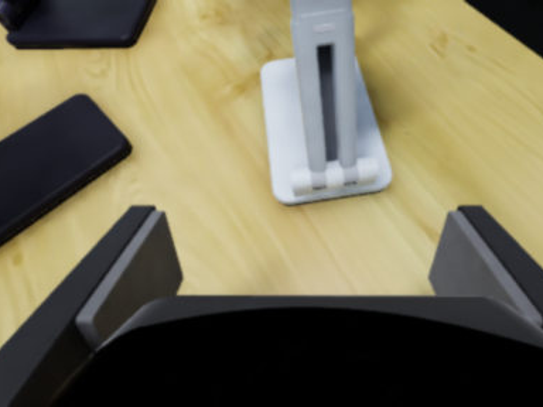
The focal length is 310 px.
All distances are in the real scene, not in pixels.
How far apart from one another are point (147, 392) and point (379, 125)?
0.193 m

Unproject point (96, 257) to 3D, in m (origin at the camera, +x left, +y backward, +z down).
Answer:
(0.038, -0.073, 0.012)

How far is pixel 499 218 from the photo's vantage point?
0.150 meters

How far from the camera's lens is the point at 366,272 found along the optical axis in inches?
5.92

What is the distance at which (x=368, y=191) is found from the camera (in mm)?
164

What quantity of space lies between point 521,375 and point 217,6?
31.3cm

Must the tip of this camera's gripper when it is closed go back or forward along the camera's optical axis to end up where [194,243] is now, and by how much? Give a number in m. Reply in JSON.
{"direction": "forward", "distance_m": 0.080}

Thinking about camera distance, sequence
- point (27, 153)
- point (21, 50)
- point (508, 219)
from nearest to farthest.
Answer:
point (508, 219) < point (27, 153) < point (21, 50)

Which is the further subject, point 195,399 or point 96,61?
point 96,61

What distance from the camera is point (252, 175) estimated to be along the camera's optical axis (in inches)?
7.35

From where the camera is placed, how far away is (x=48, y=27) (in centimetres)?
27.2

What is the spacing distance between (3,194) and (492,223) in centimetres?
24.5

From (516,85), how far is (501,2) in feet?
0.530

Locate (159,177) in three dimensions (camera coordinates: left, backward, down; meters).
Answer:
(0.067, -0.197, -0.016)

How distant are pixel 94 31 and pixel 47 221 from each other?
159 mm

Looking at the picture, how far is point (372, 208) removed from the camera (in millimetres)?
165

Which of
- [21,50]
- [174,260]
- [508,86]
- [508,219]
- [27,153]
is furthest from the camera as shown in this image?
[21,50]

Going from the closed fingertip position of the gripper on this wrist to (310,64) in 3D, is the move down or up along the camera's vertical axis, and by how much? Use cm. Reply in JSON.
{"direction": "up", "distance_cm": 6.8}

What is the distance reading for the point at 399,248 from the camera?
0.501 feet

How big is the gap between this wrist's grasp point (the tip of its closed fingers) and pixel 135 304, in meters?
0.047

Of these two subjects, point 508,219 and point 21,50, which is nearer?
point 508,219

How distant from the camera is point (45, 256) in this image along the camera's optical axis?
0.185m

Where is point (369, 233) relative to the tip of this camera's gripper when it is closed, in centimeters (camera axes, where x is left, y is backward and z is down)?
(-4.1, -6.5, 0.3)

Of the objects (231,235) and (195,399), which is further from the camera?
(231,235)

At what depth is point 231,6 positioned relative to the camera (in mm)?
266

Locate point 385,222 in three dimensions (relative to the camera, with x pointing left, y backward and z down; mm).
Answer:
(-61, -160, 10)

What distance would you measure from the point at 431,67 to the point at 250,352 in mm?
237
